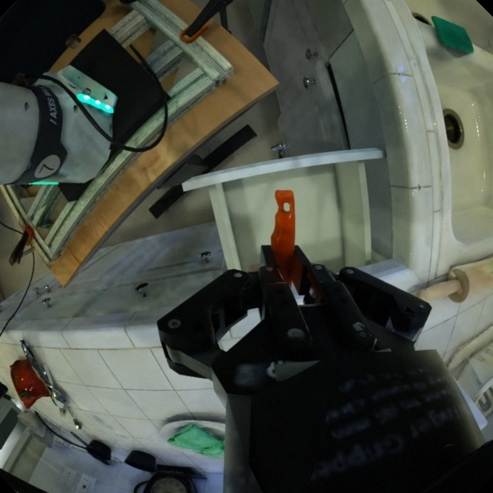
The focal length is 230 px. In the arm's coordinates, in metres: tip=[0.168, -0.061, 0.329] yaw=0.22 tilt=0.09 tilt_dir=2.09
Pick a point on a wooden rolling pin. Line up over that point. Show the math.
Wooden rolling pin: at (462, 276)
Going straight down, the gripper lands at: (257, 208)
Gap right in the image: about 0.309 m
Gap up in the image: about -0.054 m
Image right, in the arm's axes = (cos(yaw), sin(yaw)) = (cos(0.22), sin(0.22)) = (0.976, 0.218)
Image up, in the arm's axes = (-sin(yaw), cos(yaw)) = (-0.218, 0.976)
Move = gap right * image right + gap up * image up = 0.309 * (0.976, 0.218) + (-0.054) * (-0.218, 0.976) = (0.313, 0.015) m
New position = tip + move = (0.168, -0.061) + (0.313, 0.015) = (0.481, -0.046) m
Distance to move = sqrt(0.313^2 + 0.015^2) = 0.313 m
Lined up to begin with (within 0.02 m)? 0.313 >= 0.02, so no
